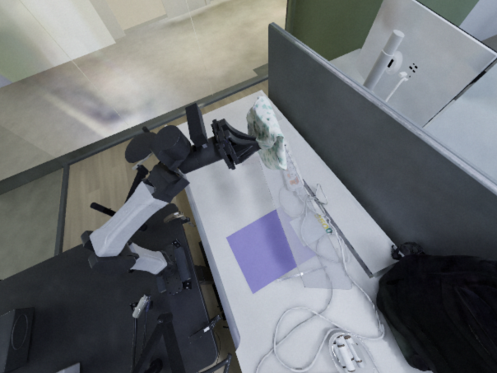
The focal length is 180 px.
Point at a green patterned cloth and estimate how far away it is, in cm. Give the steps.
Location: (273, 152)
Edge pixels: (253, 105), (280, 170)
Size in the image = sqrt((280 - 253)^2 + (170 - 105)^2) = 70 px
Physical size ≈ 17.0 cm
Depth = focal length * physical size / size in the image = 180 * 17.0 / 70 = 43.7 cm
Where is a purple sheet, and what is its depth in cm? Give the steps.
Location: (272, 253)
Edge pixels: (238, 264), (287, 240)
Size in the image = sqrt((287 - 238)^2 + (264 - 240)^2) = 55 px
Physical size ≈ 24.5 cm
Depth = focal length * physical size / size in the image = 180 * 24.5 / 55 = 80.2 cm
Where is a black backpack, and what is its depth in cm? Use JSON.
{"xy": [454, 318], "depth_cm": 46.6}
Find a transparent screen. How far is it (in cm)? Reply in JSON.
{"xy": [322, 259], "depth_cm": 51.9}
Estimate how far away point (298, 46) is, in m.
0.861
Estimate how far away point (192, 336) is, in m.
0.689
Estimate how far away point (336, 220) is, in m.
0.844
